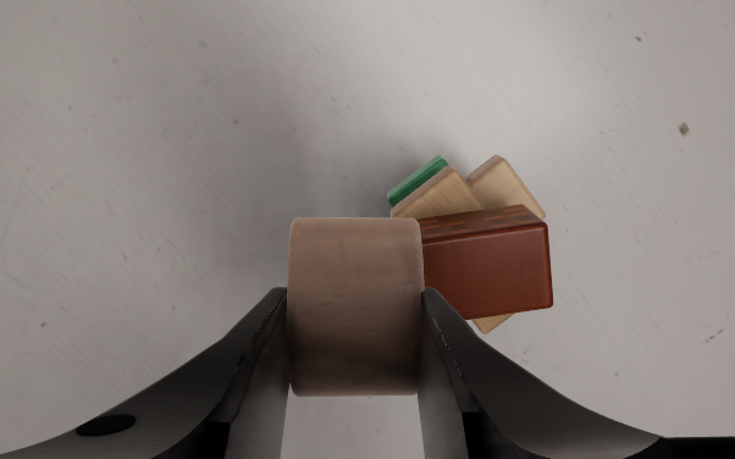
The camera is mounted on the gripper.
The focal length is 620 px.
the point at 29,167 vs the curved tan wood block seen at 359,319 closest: curved tan wood block seen at 359,319
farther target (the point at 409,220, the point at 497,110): point at 497,110
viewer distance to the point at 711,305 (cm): 36.3
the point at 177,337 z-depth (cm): 36.4
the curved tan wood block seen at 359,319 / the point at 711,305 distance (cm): 31.4
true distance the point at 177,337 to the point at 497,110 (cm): 22.2
